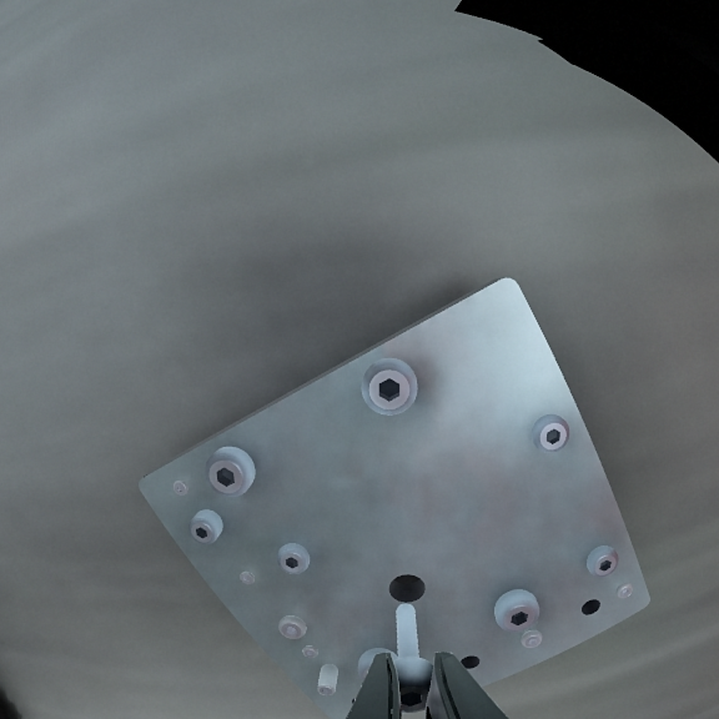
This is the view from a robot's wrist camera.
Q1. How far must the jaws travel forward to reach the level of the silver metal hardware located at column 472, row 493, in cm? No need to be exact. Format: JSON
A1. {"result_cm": 3}

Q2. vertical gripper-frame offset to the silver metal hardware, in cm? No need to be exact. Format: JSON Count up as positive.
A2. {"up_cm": 3}

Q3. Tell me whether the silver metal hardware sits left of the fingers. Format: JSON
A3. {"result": false}

